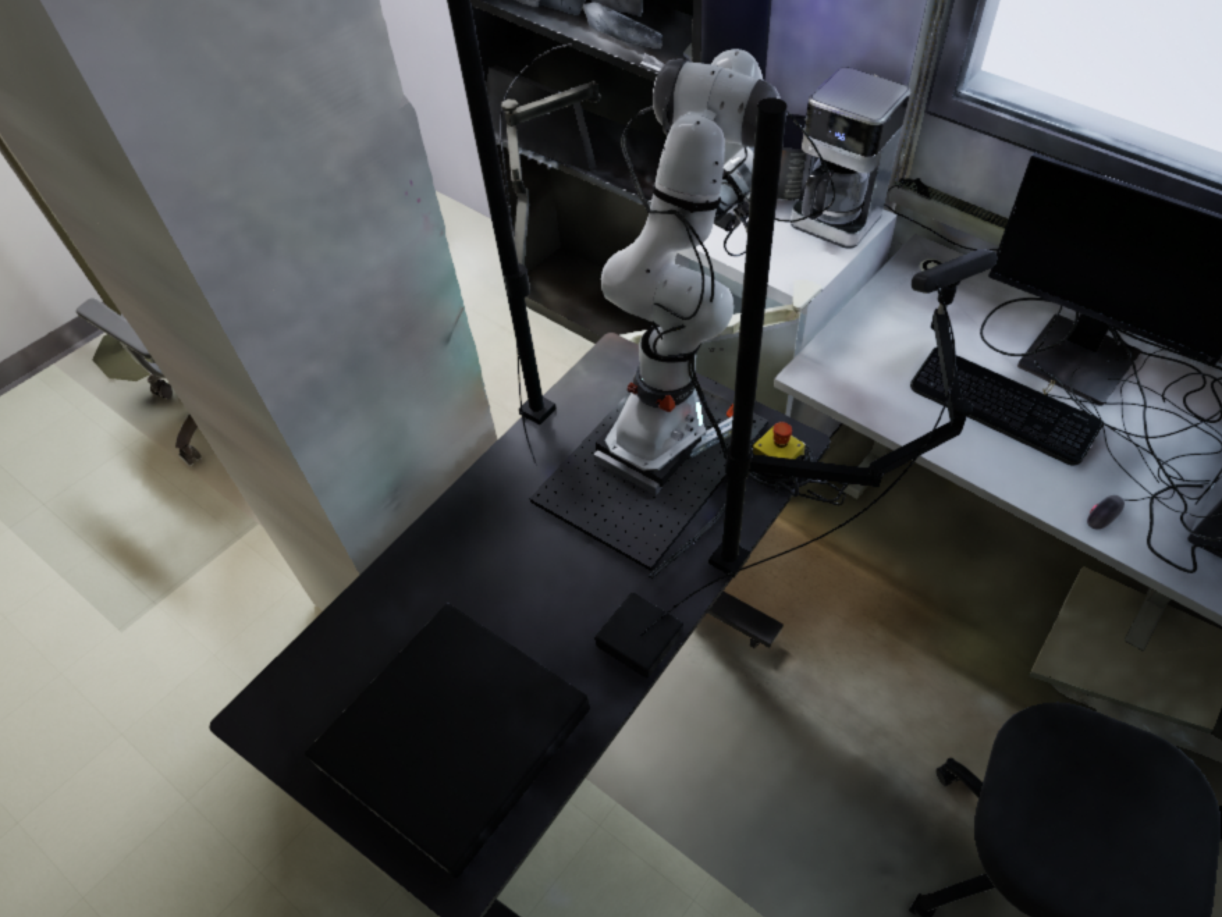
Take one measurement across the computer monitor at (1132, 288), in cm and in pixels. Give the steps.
Real size: about 52.8 cm
Edge pixels: (1095, 401), (1164, 194)
Apparent size = sqrt((1164 - 1095)^2 + (401 - 194)^2) = 218 px
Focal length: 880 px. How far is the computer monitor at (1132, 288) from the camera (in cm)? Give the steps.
Depth = focal length * real size / apparent size = 880 * 52.8 / 218 = 213.1 cm
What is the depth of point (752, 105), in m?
1.437
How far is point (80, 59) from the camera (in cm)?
106.8
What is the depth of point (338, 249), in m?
1.515
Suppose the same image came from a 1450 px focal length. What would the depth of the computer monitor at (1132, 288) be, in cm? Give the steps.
Depth = focal length * real size / apparent size = 1450 * 52.8 / 218 = 351.2 cm
